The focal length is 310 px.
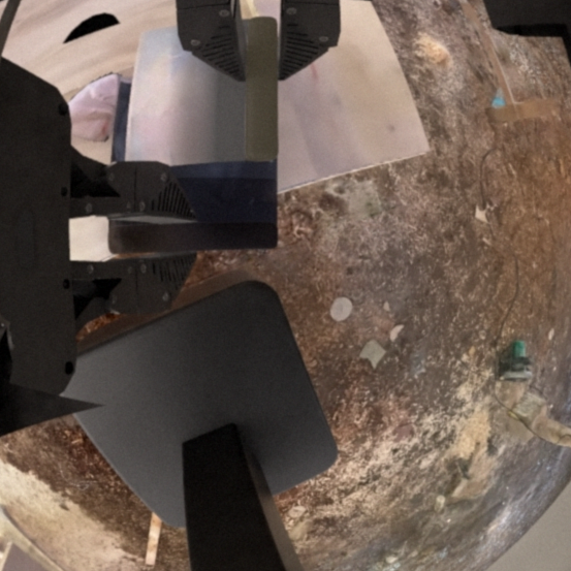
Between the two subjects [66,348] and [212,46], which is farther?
[212,46]

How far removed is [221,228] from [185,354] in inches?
19.57

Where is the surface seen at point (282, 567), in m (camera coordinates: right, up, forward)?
(-0.008, -0.394, 0.313)

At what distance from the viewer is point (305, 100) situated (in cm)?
22.4

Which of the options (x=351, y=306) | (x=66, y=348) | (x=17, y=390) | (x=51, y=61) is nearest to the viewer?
(x=17, y=390)

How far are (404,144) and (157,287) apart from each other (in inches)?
9.59

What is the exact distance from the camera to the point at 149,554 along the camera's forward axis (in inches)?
38.85

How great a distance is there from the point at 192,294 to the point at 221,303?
11.6 centimetres

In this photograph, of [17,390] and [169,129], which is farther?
[169,129]

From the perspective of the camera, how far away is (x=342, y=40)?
0.223 metres

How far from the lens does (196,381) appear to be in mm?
654

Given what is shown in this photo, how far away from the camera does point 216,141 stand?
0.171 metres

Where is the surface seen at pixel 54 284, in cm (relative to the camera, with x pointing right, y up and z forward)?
(-5.8, 0.0, 6.4)

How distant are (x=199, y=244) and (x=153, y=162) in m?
0.078

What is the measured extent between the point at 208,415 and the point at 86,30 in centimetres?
75.2

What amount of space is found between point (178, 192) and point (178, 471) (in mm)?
761

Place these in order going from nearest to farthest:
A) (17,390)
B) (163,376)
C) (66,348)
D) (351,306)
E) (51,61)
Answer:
(17,390), (66,348), (51,61), (163,376), (351,306)

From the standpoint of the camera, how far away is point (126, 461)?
2.068 feet

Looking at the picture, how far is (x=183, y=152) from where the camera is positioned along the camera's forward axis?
0.171 m

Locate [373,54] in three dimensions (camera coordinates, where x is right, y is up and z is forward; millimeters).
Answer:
(82, 220, 233)

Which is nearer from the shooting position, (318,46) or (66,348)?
(66,348)

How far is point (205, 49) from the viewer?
12.7 cm

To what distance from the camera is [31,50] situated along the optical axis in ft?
0.509
